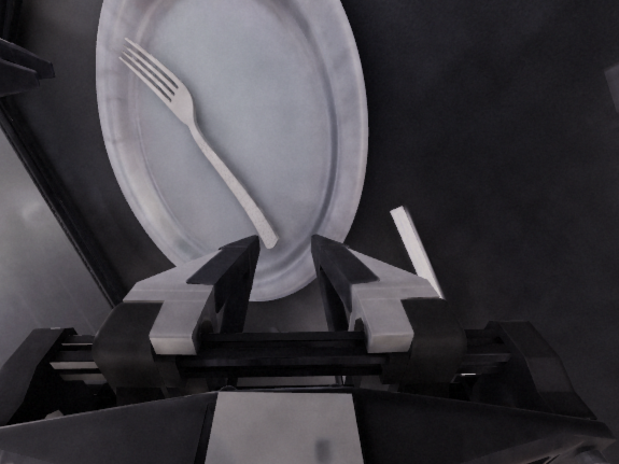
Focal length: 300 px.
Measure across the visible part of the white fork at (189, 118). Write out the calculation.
True span ≈ 17.6 cm
Edge pixels: (126, 37), (274, 228)
Apparent span = √((274 − 126)² + (228 − 37)²) = 242 px
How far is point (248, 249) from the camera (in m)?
0.138
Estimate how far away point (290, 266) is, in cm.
23.8
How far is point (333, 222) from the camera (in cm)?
19.8
